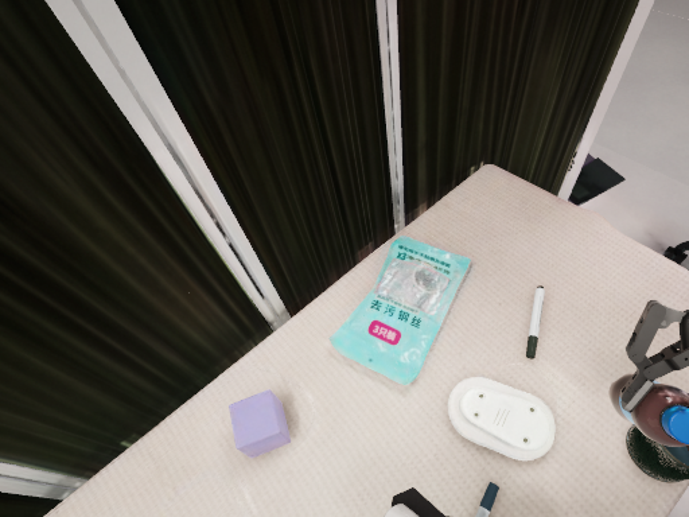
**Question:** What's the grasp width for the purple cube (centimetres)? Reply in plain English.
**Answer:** Maybe 8.4 centimetres.

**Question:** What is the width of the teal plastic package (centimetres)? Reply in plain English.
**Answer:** Maybe 14.5 centimetres.

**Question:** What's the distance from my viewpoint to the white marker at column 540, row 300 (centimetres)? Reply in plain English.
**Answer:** Estimated at 74.3 centimetres.

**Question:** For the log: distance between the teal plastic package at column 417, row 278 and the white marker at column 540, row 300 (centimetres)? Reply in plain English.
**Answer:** Just about 21.7 centimetres.

